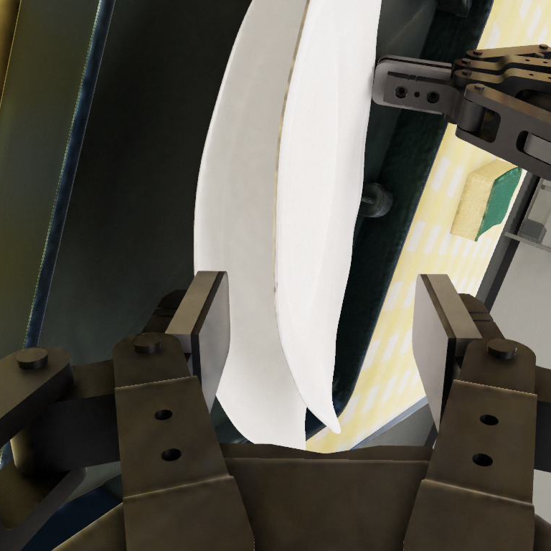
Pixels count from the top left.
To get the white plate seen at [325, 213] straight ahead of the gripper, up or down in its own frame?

down

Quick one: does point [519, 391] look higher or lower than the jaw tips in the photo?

lower

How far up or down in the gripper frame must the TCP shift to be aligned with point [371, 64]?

up by 4.7 centimeters

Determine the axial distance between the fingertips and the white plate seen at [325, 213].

about 13.8 centimeters

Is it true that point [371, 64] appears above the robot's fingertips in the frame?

yes

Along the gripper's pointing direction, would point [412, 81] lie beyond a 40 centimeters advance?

no

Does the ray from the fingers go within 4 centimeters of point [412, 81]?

no

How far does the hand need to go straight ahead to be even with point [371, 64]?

about 19.9 centimeters

